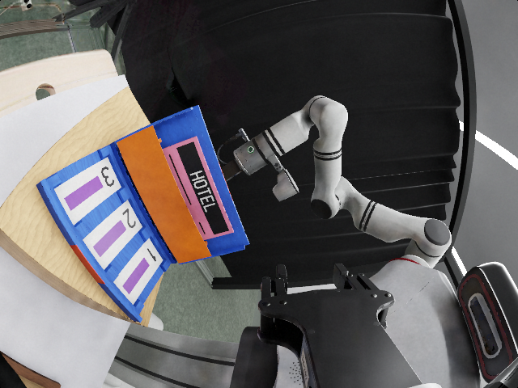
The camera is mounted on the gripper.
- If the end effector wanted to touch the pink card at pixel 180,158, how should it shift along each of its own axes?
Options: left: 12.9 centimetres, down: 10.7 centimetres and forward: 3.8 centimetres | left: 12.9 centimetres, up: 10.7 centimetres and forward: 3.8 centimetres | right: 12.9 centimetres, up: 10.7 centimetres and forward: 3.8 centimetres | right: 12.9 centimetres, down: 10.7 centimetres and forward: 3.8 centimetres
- left: 12.9 centimetres, up: 10.7 centimetres and forward: 3.8 centimetres
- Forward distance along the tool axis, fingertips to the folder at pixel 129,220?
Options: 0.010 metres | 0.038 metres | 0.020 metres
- 0.038 metres
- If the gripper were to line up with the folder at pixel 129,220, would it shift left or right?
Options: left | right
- left
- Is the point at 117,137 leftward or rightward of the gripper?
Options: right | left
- left
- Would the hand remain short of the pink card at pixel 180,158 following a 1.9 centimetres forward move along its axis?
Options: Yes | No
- Yes
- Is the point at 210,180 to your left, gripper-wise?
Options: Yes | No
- Yes
